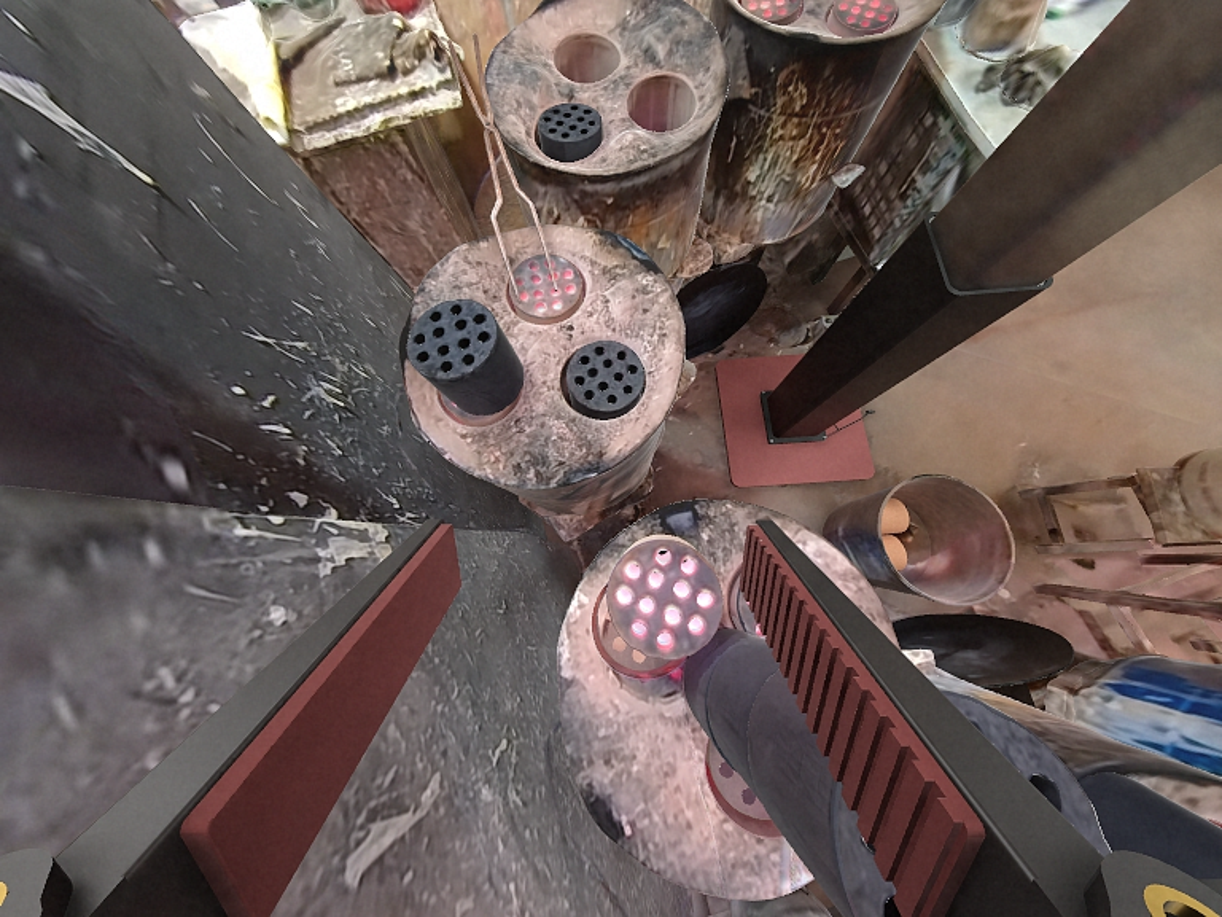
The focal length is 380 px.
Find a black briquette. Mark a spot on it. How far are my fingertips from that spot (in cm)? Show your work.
Where the fingertips would meet: at (601, 536), depth ≈ 12.2 cm
Black briquette: at (465, 349), depth ≈ 39.5 cm
Ahead = object depth - fingertip depth = 39.5 - 12.2 = 27.3 cm
Right of the fingertips ≈ -14.9 cm
Down from the fingertips ≈ -13.8 cm
Total distance = sqrt(ahead^2 + right^2 + down^2) = sqrt(27.3^2 + (-14.9)^2 + (-13.8)^2) = 34.0 cm
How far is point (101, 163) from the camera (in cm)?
30.4
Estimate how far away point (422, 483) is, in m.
0.612
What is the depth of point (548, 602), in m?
0.820
